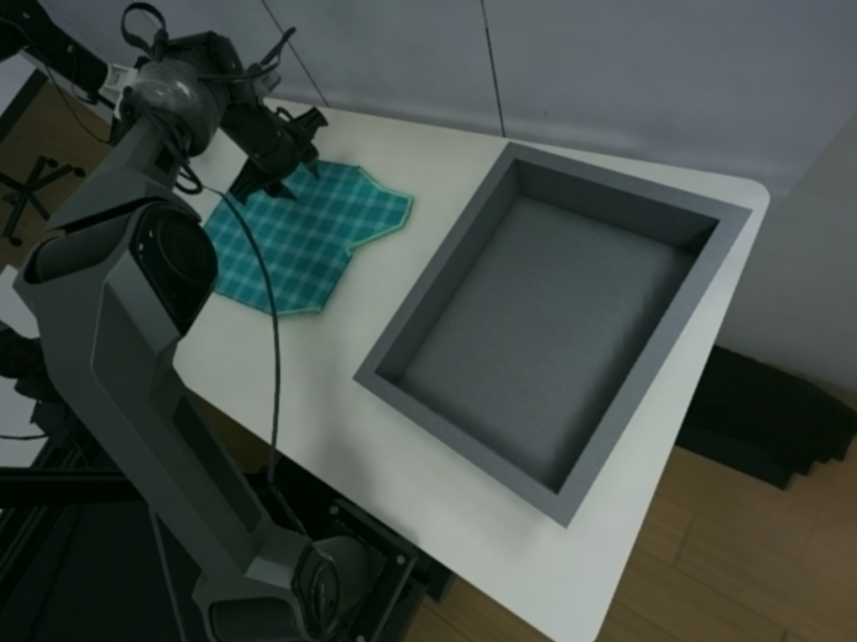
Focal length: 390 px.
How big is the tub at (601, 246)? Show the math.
Physical size ≈ 38.1 cm
Edges: (459, 453), (624, 173)
Size in the image = √((624 - 459)² + (453 - 173)²) = 325 px
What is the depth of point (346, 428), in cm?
56.5
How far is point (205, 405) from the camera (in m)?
1.630
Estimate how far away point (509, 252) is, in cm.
56.1
